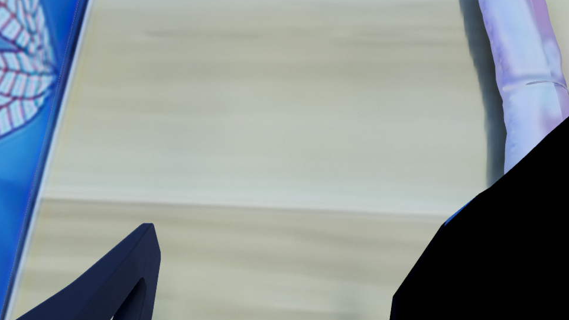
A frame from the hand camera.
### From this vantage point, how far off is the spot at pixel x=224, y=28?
34.6 cm

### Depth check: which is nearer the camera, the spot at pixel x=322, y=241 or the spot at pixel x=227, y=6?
the spot at pixel x=322, y=241

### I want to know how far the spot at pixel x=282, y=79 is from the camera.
32.5 cm

